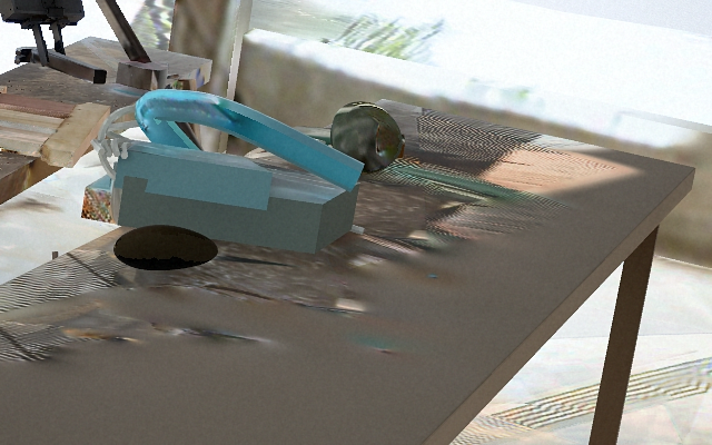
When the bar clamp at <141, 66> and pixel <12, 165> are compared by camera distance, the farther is the bar clamp at <141, 66>.
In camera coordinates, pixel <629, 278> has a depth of 4.33 m.
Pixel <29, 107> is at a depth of 4.26 m.
